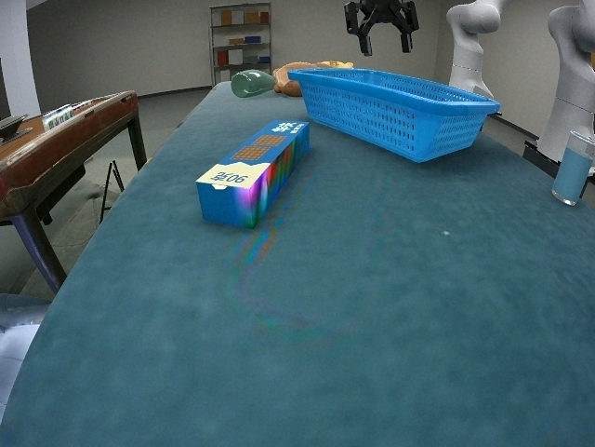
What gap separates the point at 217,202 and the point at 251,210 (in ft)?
0.112

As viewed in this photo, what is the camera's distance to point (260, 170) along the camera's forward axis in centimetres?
26.3

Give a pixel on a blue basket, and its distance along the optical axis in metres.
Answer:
(434, 117), 0.329 metres

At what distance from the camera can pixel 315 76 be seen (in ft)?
1.452

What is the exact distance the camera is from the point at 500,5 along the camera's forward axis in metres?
0.631

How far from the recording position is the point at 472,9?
648mm

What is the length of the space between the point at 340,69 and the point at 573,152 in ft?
1.595

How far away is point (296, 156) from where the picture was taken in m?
0.362

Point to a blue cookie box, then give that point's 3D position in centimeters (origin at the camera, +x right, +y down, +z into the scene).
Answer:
(229, 200), at (-5.9, -2.0, 24.9)

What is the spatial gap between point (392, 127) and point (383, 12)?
9.41 inches

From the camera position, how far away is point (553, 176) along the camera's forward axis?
47.5 cm

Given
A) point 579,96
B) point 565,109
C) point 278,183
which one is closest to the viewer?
point 278,183

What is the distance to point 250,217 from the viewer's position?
9.94 inches

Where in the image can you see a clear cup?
[579, 148]

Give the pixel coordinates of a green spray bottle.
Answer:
(257, 87)

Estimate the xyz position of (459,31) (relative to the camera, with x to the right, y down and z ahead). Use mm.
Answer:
(572, -677, 763)

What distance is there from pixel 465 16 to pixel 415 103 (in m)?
0.785

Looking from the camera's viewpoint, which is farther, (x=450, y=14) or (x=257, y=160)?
(x=450, y=14)

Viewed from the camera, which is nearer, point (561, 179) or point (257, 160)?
point (257, 160)

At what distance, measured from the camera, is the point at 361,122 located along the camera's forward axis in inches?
17.33

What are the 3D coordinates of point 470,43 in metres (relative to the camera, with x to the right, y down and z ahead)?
(0.598, -0.620, 0.749)
